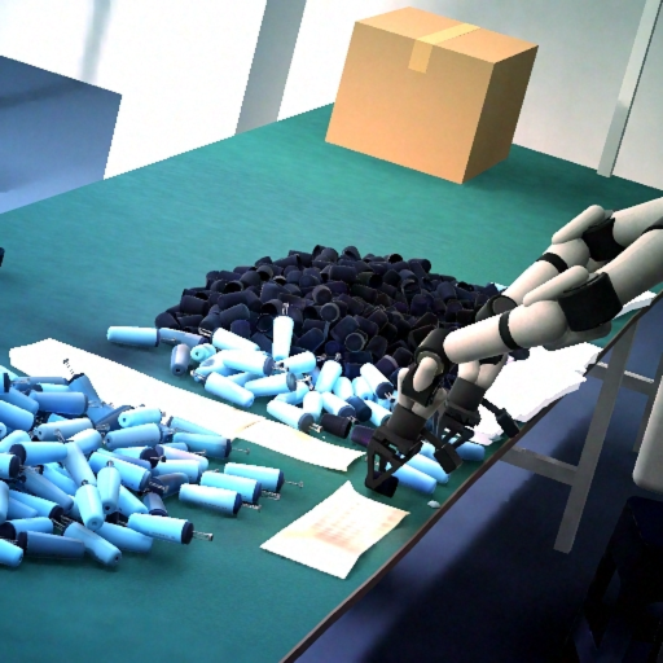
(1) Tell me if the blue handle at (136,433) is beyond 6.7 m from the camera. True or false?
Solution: False.
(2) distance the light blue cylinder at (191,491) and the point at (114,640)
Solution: 0.5 m.
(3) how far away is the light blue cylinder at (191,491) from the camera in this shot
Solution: 3.5 m.
